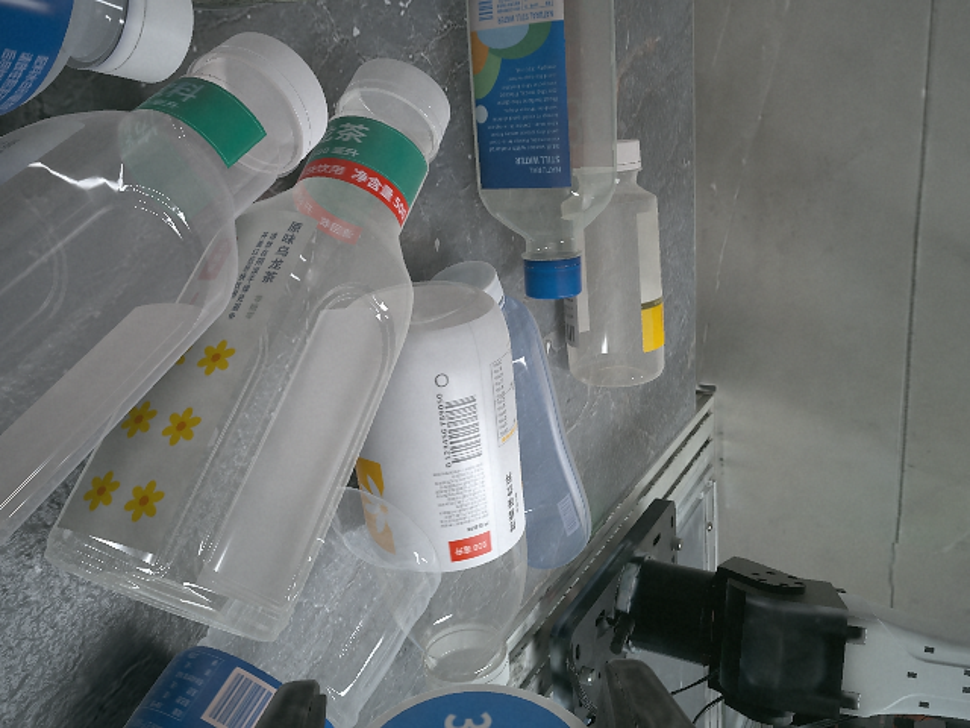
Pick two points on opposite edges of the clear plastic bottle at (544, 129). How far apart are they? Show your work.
Real span: about 7.2 cm
Edges: (474, 131), (616, 127)
Span in the image = sqrt((616 - 474)^2 + (131 - 127)^2) = 142 px
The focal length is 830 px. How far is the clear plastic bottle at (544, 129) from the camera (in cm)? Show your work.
Distance from the camera = focal length * real span / span in the image = 830 * 7.2 / 142 = 42.1 cm
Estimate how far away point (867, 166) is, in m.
0.732
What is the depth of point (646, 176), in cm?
64.1
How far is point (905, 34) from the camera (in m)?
0.688
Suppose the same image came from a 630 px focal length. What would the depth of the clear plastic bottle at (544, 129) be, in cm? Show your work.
Distance from the camera = focal length * real span / span in the image = 630 * 7.2 / 142 = 31.9 cm
